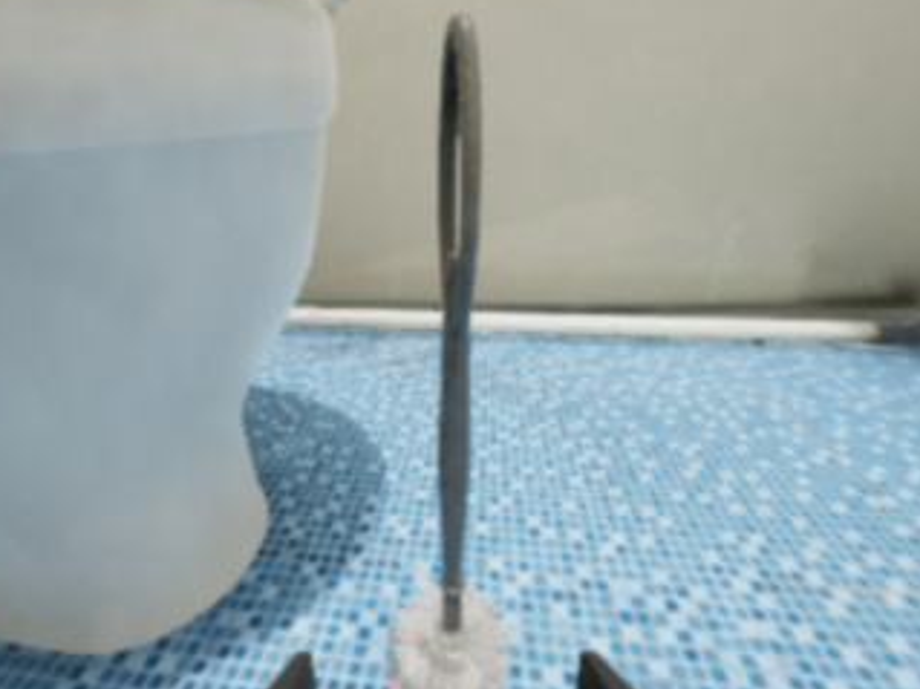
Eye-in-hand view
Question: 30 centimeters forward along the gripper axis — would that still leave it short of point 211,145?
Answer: No.

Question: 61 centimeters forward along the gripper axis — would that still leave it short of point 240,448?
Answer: No.

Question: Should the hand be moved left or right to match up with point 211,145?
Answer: left

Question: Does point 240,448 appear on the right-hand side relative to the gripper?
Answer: No.

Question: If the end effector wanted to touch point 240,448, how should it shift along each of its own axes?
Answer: Left: 16.1 centimeters / down: 8.3 centimeters / forward: 26.7 centimeters.

